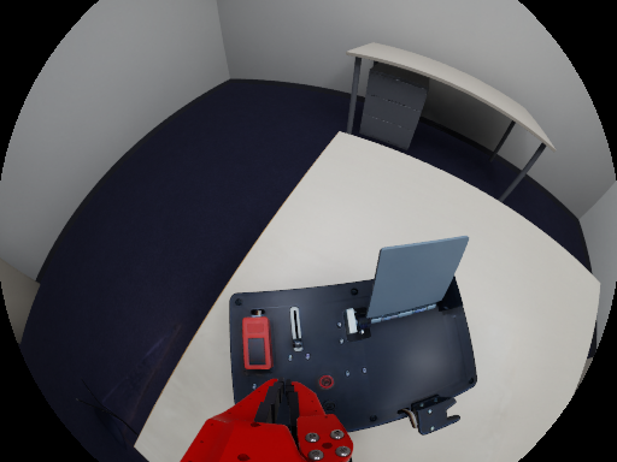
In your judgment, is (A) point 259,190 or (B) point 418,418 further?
(A) point 259,190

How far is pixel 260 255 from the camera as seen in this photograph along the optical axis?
0.317 m

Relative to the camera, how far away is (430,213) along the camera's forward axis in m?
0.357

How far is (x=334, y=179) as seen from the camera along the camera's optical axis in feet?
1.302

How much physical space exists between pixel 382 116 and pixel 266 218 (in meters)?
1.141

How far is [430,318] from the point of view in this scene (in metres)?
0.189

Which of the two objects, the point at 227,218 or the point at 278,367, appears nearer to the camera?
the point at 278,367

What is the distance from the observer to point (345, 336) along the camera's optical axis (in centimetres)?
18.5

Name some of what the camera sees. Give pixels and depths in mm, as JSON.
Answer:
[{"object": "black task board box", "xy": [366, 359], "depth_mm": 172}]

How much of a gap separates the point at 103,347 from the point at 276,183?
1622 millimetres

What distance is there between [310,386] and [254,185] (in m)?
1.338

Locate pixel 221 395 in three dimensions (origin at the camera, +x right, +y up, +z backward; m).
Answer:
(-0.115, -0.217, -0.209)

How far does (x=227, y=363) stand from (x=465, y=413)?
14.17 inches

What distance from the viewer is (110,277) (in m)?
1.005

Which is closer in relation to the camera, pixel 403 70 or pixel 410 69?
pixel 410 69

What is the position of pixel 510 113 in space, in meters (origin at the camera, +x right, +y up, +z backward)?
(1.282, 0.746, -0.783)

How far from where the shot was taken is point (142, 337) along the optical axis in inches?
33.03

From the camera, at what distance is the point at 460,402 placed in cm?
18.6
